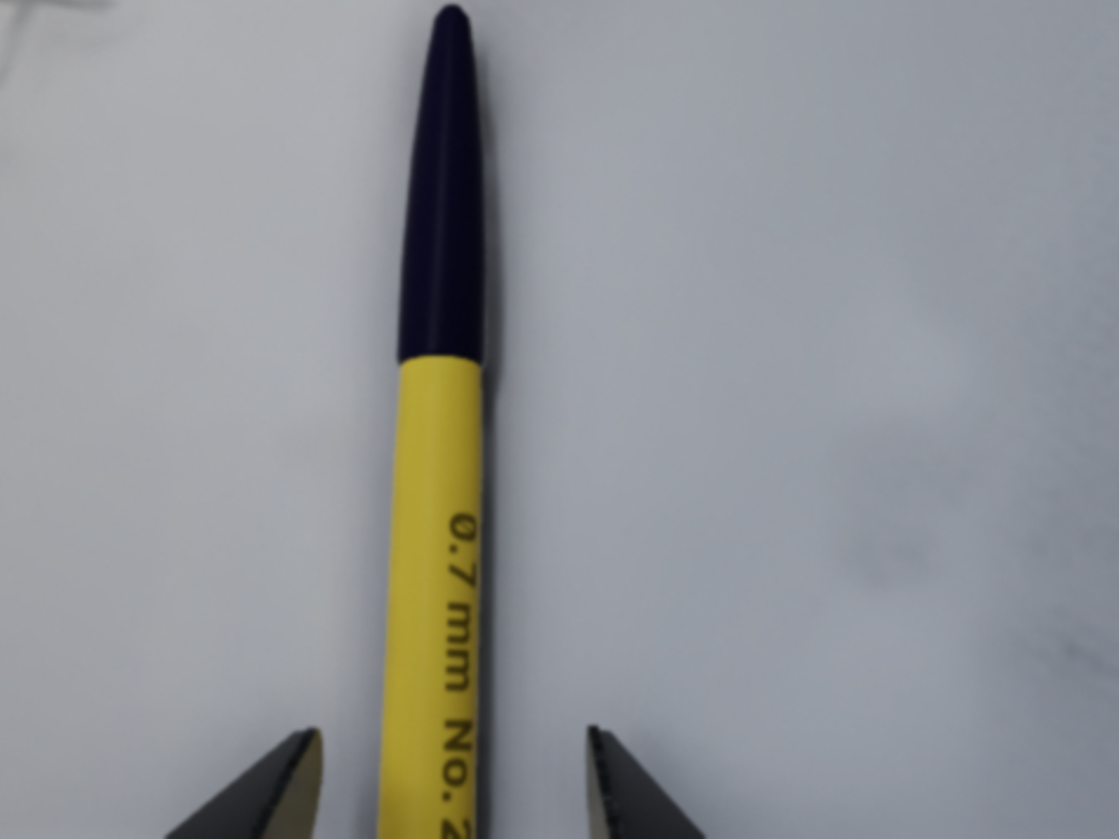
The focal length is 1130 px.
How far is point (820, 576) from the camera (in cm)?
13.8
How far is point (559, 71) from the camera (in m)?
0.160
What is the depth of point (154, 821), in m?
0.129
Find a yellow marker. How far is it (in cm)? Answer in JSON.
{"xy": [427, 710], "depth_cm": 12.3}
